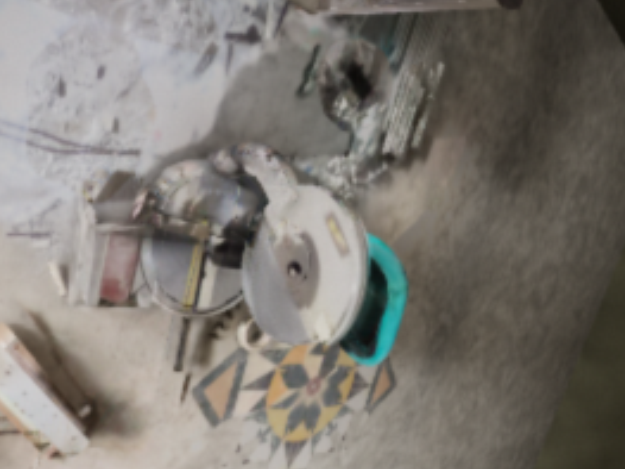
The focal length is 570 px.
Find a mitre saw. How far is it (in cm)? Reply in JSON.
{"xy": [196, 253], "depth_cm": 123.1}
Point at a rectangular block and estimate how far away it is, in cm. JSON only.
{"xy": [17, 374], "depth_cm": 102.6}
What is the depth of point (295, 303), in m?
1.037
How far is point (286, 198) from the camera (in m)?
1.038
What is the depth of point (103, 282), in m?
1.110
